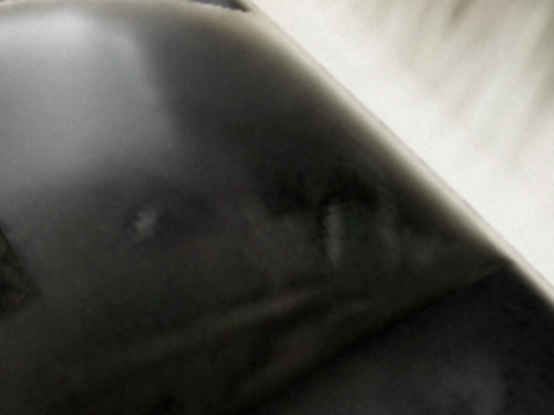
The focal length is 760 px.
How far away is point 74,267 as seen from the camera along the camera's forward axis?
3.76 inches

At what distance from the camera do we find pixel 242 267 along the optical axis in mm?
105

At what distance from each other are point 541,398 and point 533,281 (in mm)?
27

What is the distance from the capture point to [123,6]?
137mm

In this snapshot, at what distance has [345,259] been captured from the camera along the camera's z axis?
11.5 cm

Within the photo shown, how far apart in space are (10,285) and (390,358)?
0.193 feet

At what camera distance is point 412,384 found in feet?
0.399

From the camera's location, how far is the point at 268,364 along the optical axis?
4.25 inches

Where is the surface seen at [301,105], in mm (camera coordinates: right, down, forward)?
(4, -18, 135)

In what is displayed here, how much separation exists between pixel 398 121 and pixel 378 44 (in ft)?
0.093

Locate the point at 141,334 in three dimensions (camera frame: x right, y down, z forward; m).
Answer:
(-0.017, 0.016, 0.096)

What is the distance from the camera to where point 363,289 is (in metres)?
0.117

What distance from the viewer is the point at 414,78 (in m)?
0.214

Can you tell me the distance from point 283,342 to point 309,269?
0.011m

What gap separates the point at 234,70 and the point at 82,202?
0.144 ft

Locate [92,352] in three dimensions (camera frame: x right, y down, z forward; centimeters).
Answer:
(-2.2, 1.7, 9.3)

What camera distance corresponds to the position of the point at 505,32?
0.188m
